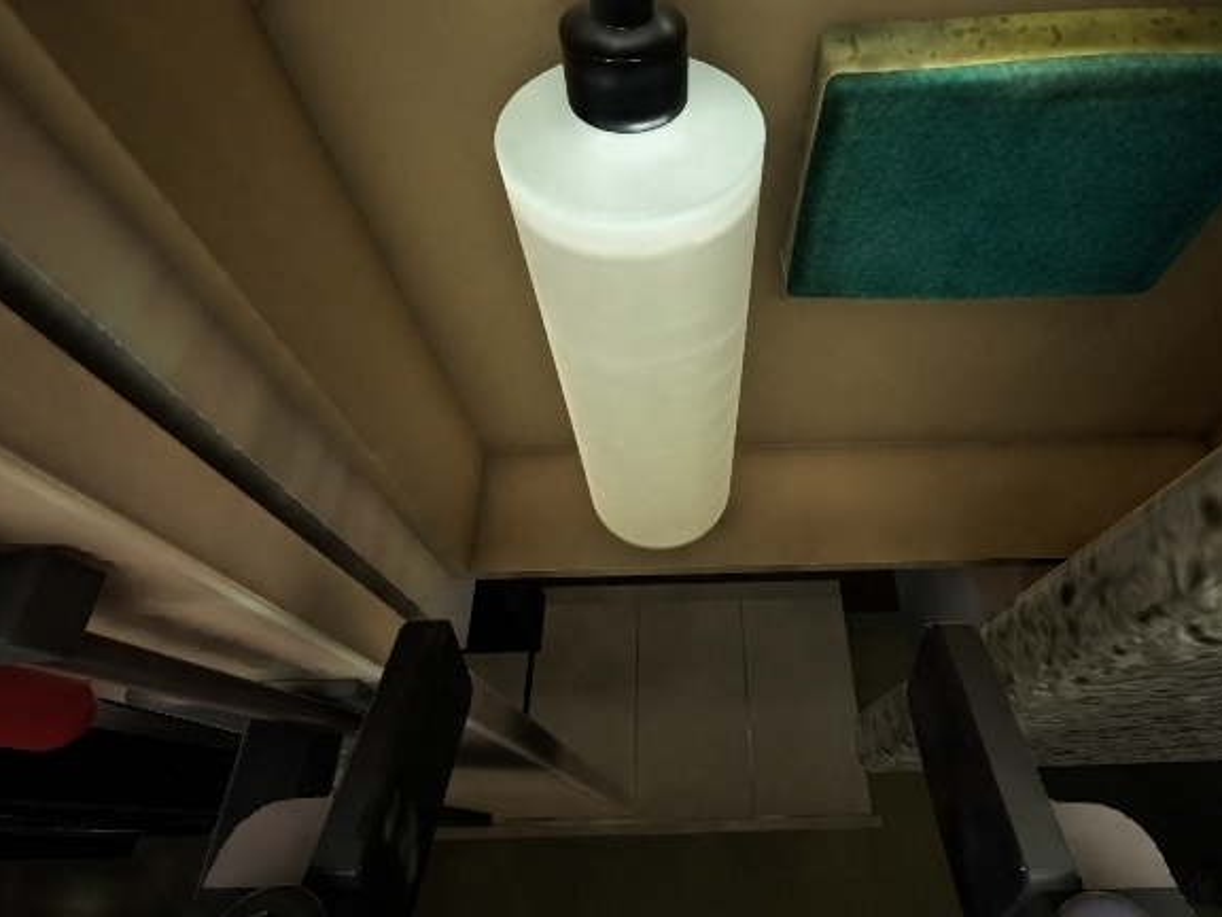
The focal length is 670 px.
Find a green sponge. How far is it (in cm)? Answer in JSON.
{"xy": [883, 172], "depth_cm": 17.8}
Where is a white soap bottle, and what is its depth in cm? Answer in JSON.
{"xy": [652, 289], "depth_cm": 15.6}
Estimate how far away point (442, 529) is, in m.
0.271
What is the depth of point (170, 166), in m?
0.129
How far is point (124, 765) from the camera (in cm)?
26.7
